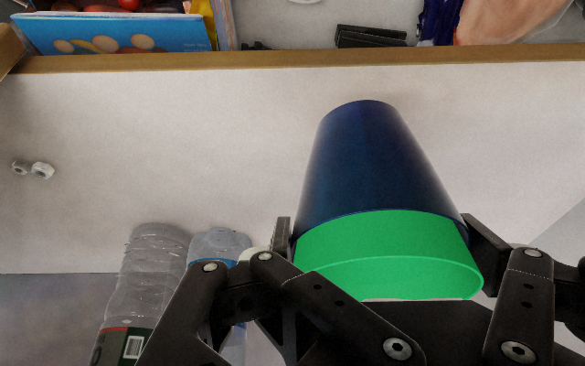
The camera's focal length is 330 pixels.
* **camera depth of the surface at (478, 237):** 135 mm
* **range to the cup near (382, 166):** 134 mm
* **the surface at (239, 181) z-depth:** 289 mm
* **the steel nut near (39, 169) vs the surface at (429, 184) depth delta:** 132 mm
